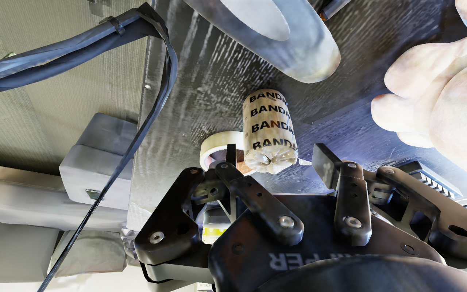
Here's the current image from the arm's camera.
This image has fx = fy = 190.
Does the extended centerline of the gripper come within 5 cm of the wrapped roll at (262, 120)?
Yes
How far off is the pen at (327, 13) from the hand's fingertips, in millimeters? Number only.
111
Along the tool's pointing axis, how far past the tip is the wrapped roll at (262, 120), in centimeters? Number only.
1.4
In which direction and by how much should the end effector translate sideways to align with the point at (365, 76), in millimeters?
96 right
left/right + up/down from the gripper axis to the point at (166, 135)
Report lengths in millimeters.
131 left, 22 down
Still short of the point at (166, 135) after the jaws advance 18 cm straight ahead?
No
